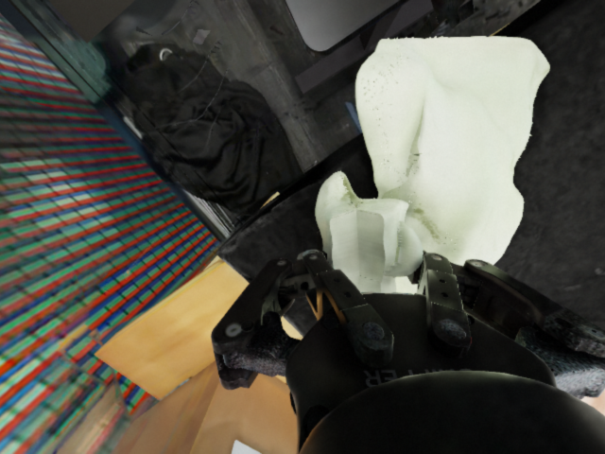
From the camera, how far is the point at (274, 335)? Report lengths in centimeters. 8.3 centimeters
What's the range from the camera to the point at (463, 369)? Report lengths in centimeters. 6.3 centimeters
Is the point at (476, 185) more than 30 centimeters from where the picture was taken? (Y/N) N
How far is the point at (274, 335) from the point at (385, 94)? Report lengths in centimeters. 12.4 centimeters
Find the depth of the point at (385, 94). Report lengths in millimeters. 110 millimeters
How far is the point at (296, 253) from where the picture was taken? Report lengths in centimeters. 22.2 centimeters
